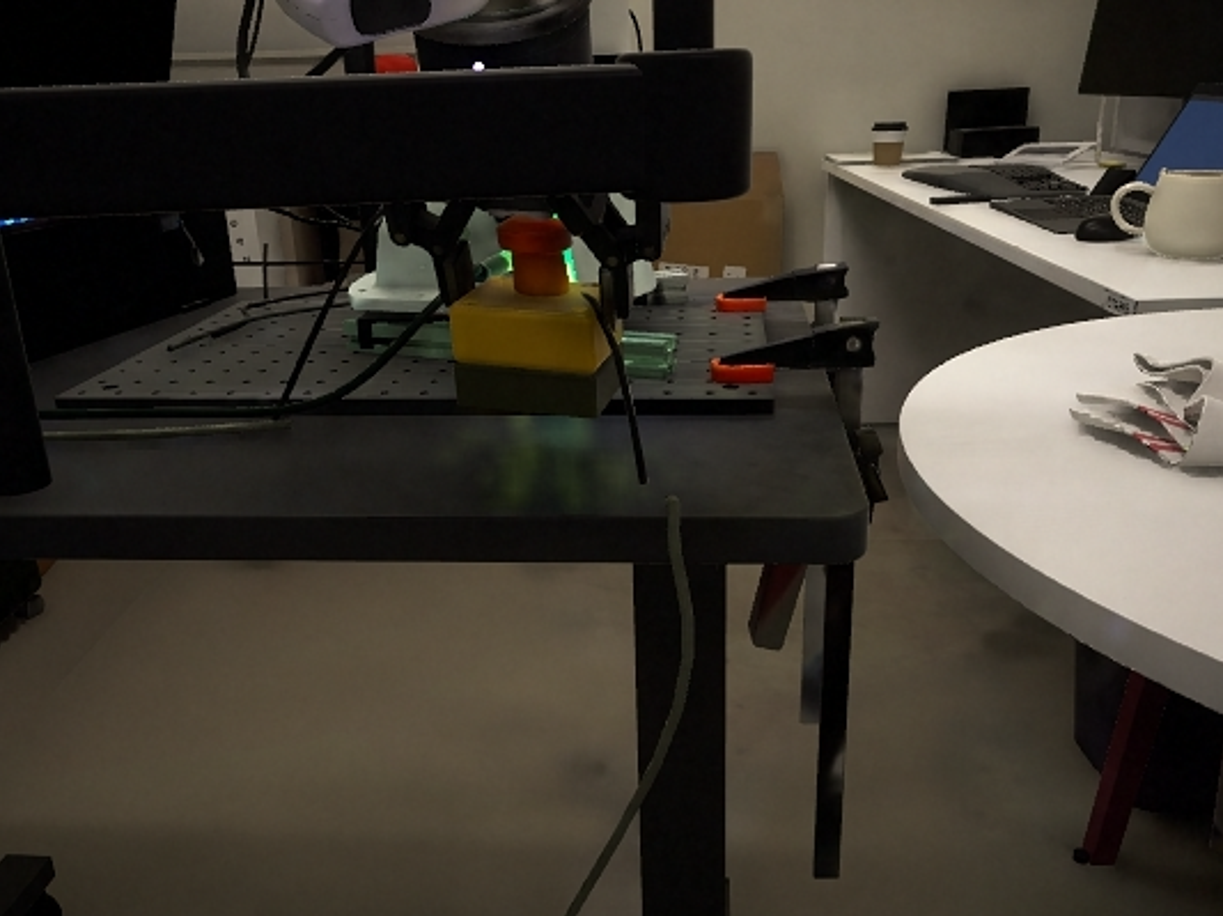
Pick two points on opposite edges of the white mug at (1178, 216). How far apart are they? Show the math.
True size ≈ 10.7 cm
Opposite edges: (1178, 169), (1178, 256)
Size in the image = 256 − 169 = 87 px
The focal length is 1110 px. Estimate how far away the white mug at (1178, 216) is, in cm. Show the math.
Depth = focal length × true size / size in the image = 1110 × 10.7 / 87 = 136.5 cm
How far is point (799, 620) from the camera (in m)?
2.090
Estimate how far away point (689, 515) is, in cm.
52.2
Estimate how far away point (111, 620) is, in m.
2.199
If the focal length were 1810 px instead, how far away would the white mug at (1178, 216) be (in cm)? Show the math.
Depth = focal length × true size / size in the image = 1810 × 10.7 / 87 = 222.6 cm
